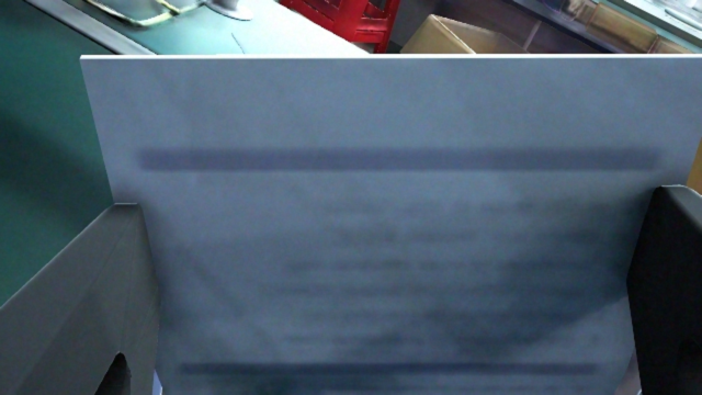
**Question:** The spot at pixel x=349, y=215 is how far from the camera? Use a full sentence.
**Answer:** The z-distance from the camera to the spot at pixel x=349, y=215 is 8.6 cm.

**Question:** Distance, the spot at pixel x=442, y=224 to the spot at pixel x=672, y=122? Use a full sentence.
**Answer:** The distance separating the spot at pixel x=442, y=224 and the spot at pixel x=672, y=122 is roughly 2.4 cm.

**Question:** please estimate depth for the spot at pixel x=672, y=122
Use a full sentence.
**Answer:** From the viewpoint of this photo, the spot at pixel x=672, y=122 is 7.8 cm away.

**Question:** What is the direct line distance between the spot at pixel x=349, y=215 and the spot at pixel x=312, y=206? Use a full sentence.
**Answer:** distance from the spot at pixel x=349, y=215 to the spot at pixel x=312, y=206 is roughly 0.4 cm

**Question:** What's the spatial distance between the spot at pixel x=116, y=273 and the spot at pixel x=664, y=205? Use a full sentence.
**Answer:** As the crow flies, the spot at pixel x=116, y=273 to the spot at pixel x=664, y=205 is 5.2 cm.

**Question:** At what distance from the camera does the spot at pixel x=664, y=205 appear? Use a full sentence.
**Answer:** Measured from the camera, the spot at pixel x=664, y=205 is 8.0 cm away.

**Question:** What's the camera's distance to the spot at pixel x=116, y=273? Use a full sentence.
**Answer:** Along the camera's viewing axis, the spot at pixel x=116, y=273 is 7.6 cm out.

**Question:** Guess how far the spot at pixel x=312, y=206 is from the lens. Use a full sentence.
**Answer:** The camera depth at the spot at pixel x=312, y=206 is 8.5 cm.

